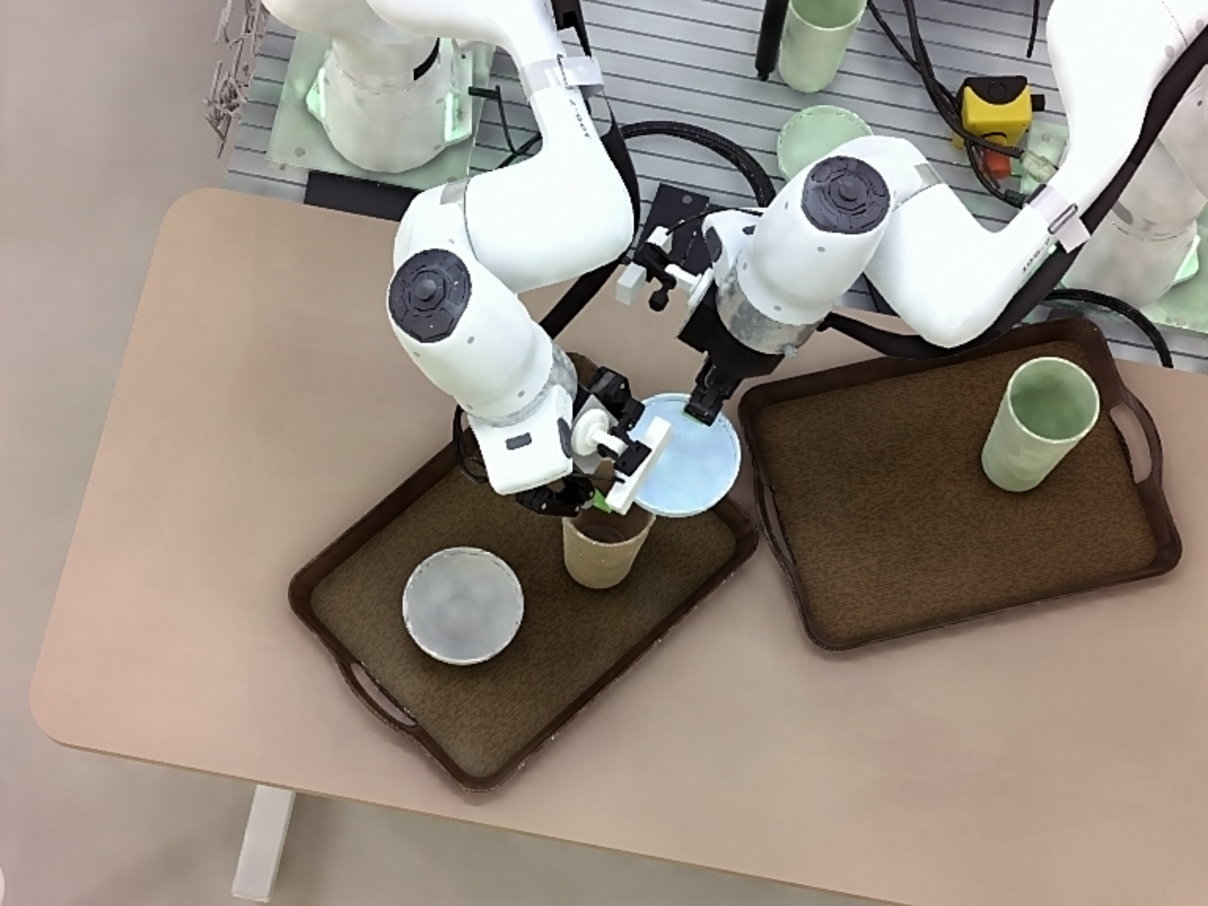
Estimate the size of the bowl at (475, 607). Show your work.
Real span ~ 11.4 cm
Opposite edges: (402, 606), (523, 606)
Apparent span = 523 - 402 = 121 px
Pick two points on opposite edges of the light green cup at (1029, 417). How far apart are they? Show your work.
Real span ~ 8.4 cm
Opposite edges: (1005, 394), (1066, 453)
Apparent span = sqrt((1066 - 1005)**2 + (453 - 394)**2) = 85 px
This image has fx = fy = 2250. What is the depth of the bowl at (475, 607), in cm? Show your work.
Distance from the camera = focal length * real span / apparent span = 2250 * 11.4 / 121 = 212.0 cm
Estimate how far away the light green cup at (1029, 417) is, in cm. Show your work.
Distance from the camera = focal length * real span / apparent span = 2250 * 8.4 / 85 = 222.4 cm
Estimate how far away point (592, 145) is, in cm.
170.4
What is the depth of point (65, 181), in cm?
332.3
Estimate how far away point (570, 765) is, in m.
2.13
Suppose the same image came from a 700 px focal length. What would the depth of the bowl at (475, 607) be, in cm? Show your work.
Distance from the camera = focal length * real span / apparent span = 700 * 11.4 / 121 = 66.0 cm
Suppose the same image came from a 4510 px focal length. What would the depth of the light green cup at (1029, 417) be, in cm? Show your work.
Distance from the camera = focal length * real span / apparent span = 4510 * 8.4 / 85 = 445.7 cm
